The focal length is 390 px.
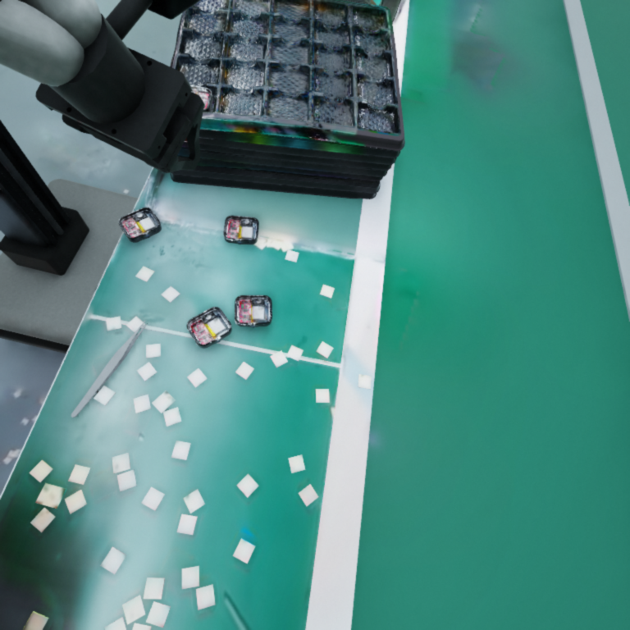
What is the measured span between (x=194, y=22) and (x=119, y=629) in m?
0.69

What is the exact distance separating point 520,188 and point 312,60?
1.226 ft

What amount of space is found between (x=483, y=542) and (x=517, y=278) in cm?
33.9

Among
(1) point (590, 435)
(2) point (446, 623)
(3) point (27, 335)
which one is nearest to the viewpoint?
(2) point (446, 623)

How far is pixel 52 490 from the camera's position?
1.198 ft

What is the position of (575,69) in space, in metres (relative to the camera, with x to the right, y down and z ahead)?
(0.521, -0.492, 0.772)

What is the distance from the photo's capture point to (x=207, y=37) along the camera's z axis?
50.6cm

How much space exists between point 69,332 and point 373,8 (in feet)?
3.07

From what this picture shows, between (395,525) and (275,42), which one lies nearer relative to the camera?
(395,525)

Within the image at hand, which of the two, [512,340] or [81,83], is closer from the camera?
[81,83]

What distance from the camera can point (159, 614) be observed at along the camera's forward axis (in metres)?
0.34

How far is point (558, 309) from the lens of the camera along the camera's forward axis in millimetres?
529

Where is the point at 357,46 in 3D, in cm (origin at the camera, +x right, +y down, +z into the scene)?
(5.7, -36.2, 52.0)

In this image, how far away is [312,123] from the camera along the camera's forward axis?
456mm

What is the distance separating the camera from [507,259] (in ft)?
1.81

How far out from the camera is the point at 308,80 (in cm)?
49.2

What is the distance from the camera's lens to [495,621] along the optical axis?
372mm
